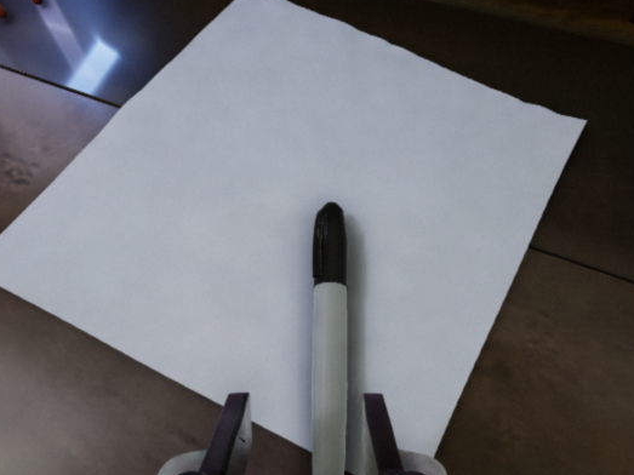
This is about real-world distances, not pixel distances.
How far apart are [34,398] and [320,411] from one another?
0.134 m

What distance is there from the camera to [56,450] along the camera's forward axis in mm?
182

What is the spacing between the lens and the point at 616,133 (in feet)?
0.896

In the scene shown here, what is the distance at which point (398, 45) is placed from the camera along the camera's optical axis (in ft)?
1.069

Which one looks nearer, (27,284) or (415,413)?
(415,413)

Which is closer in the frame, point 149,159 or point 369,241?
point 369,241

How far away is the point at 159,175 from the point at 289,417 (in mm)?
162

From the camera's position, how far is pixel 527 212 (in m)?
0.237

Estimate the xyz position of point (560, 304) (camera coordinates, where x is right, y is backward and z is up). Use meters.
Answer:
(0.124, -0.210, -0.034)

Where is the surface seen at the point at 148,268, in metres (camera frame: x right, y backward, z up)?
(-0.091, -0.224, -0.017)

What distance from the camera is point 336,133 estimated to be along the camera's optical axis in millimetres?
271

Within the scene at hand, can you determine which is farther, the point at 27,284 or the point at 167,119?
the point at 167,119

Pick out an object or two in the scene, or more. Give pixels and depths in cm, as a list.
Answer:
- red handled pliers [3,13]: 34.1 cm

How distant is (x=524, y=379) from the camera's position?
19.3cm

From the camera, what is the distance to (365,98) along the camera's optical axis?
11.41 inches

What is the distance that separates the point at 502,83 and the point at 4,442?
1.182ft

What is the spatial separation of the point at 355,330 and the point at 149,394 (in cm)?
10.1

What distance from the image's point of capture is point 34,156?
0.268 metres
